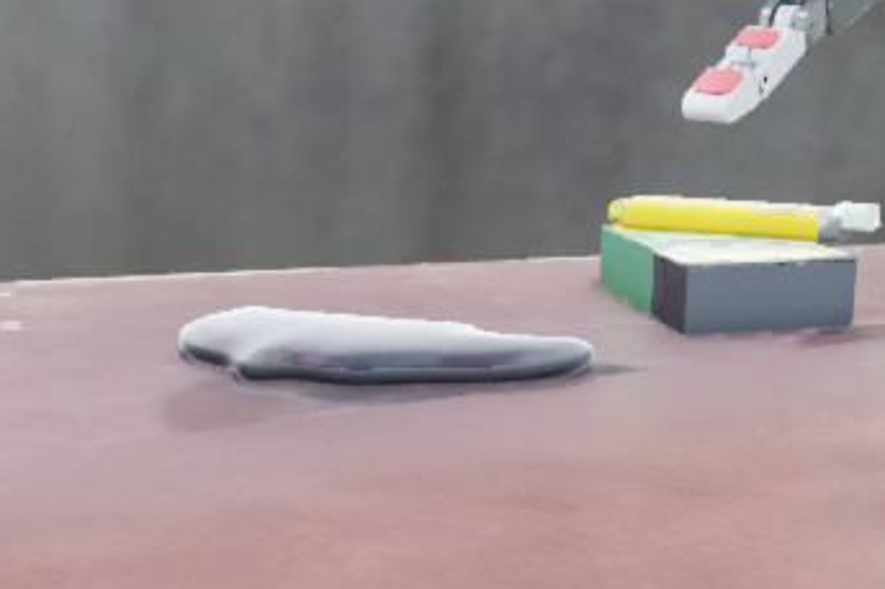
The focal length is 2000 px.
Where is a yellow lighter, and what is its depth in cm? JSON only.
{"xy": [865, 217], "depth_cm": 70.1}
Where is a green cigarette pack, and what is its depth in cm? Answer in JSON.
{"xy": [762, 299], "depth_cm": 67.1}
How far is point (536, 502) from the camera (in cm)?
47.5
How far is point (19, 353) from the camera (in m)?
0.641
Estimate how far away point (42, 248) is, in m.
2.293
